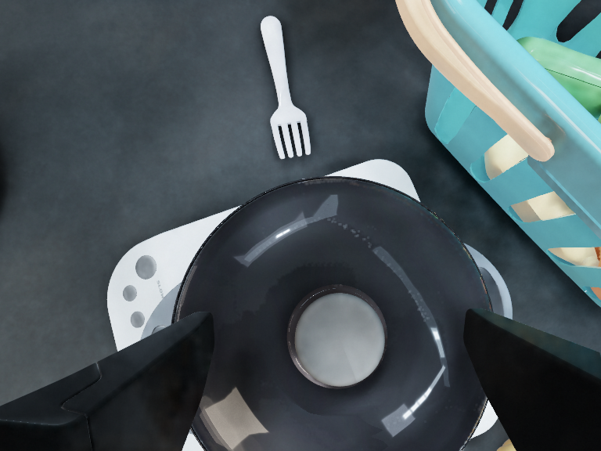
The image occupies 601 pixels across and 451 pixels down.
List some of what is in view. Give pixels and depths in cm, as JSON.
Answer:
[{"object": "white fork", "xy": [291, 115], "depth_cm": 25.8}, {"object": "teal basket", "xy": [481, 102], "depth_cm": 13.8}]

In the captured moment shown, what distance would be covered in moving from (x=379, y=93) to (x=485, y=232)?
116 mm

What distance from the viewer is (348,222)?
5.43 inches

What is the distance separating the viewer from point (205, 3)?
0.922 ft

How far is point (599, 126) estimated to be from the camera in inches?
4.68

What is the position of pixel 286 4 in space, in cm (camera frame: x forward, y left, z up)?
(28.0, 0.9, 15.7)

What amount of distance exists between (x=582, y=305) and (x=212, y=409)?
9.09 inches

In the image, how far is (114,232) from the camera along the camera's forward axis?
250mm

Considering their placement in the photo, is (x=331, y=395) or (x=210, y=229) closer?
(x=331, y=395)

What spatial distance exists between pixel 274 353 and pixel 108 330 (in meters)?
0.152

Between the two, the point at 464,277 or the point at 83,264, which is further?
the point at 83,264

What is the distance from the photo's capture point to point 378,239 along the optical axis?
136mm

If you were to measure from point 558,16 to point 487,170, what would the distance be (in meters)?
0.118

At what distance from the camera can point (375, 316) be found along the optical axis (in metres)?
0.118

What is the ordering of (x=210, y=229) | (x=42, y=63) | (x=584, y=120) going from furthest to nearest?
(x=42, y=63) > (x=210, y=229) > (x=584, y=120)

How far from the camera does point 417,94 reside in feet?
0.870

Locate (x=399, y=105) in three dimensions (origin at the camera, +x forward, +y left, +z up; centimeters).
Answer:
(26.4, -6.8, 8.2)

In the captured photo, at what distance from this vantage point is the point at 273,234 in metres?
0.138
